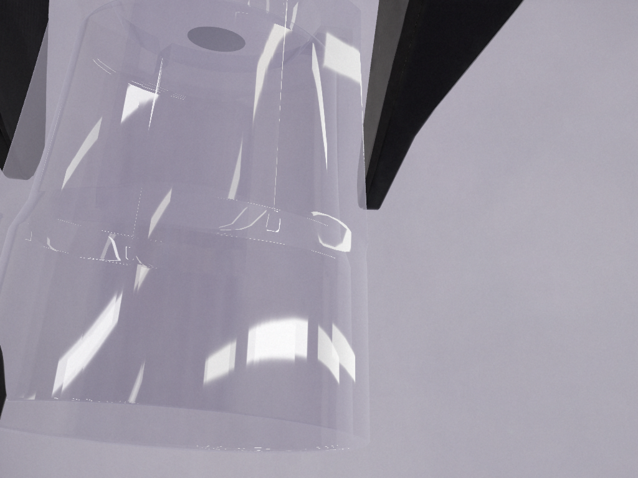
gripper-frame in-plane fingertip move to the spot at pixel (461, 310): 4 inches right / 4 inches down
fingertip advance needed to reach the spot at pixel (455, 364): 16 inches
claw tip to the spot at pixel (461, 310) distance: 17 inches
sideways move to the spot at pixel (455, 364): 4 inches right
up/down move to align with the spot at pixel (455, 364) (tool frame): 5 inches down
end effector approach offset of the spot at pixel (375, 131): 2 inches
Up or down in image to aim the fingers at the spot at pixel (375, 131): Up
